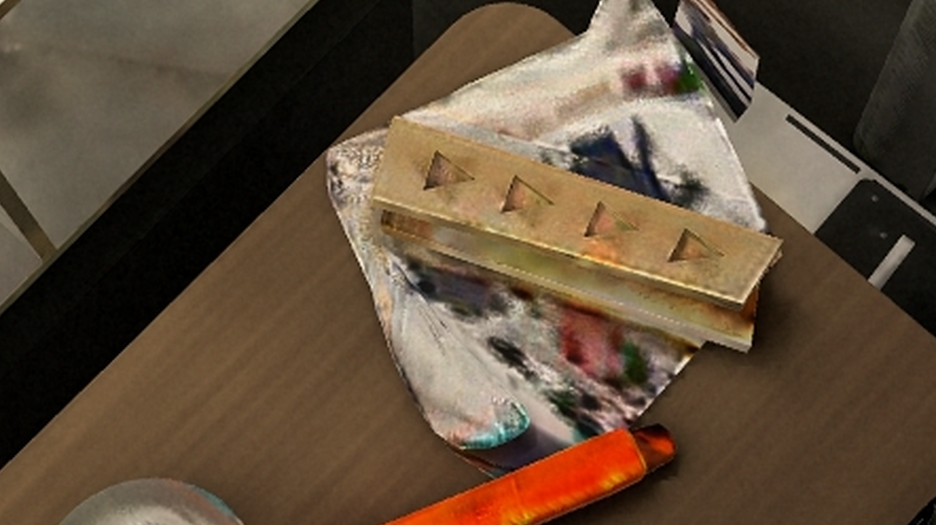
- the wooden block at (600, 261) overall length: 20.4 centimetres
